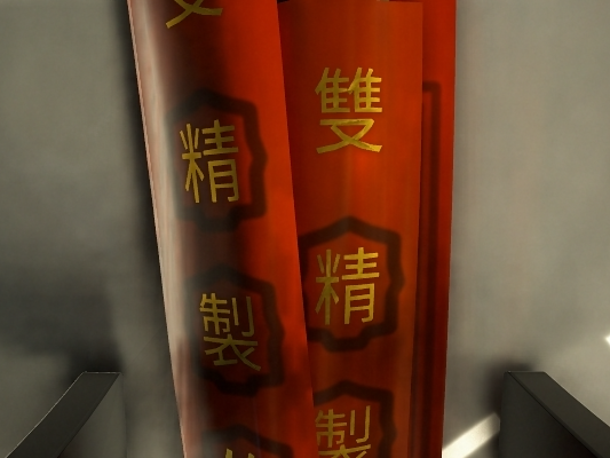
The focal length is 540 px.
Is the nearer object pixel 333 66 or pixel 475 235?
pixel 333 66

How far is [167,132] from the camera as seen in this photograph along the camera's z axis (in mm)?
85

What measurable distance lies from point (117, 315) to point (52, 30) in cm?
5.2

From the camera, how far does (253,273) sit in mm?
81

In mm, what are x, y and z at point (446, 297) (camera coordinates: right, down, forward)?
(25, 12, 97)

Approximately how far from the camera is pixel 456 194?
98 millimetres

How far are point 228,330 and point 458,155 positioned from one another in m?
0.051

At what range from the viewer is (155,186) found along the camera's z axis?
0.297 feet

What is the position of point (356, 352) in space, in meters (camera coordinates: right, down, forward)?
(0.008, 0.020, 0.086)

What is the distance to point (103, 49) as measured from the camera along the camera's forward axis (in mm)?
92

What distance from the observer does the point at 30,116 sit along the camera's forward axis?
0.093m

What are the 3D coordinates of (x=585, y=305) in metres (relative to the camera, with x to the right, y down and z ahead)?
(0.052, 0.014, 0.102)

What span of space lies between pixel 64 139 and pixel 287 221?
4.5 cm

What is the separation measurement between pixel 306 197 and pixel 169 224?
24mm

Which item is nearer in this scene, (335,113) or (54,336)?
(335,113)

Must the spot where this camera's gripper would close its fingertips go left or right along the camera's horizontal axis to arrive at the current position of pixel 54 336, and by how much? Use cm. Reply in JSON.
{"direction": "left", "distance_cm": 4.9}

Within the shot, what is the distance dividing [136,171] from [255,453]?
0.052m

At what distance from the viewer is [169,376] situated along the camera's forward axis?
0.332 feet

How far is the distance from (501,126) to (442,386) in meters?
0.048

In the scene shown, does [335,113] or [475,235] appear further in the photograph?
[475,235]

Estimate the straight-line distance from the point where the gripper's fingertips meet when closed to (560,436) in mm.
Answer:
47

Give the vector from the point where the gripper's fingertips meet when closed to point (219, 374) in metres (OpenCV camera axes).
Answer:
(-0.016, -0.012, -0.024)

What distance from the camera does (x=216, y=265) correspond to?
83mm

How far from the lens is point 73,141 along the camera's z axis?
0.094 metres
